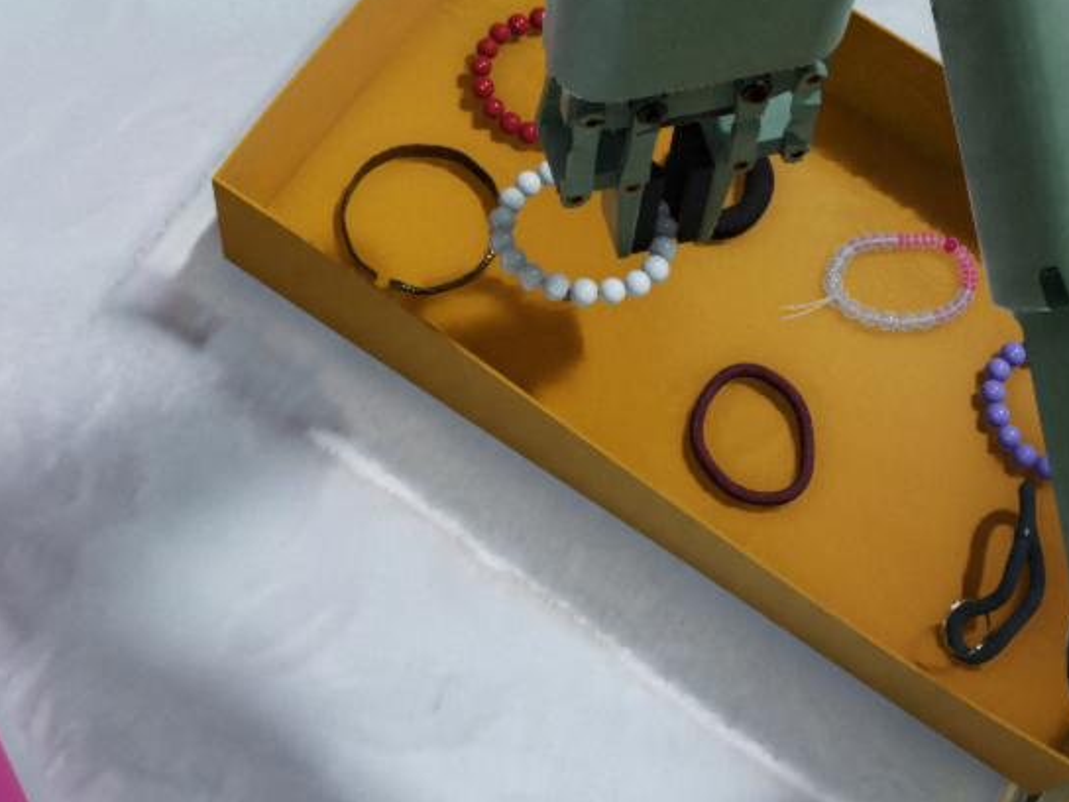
A grasp on the dark red hair tie @ (708, 460) requires a jaw opening of about 0.046 metres.
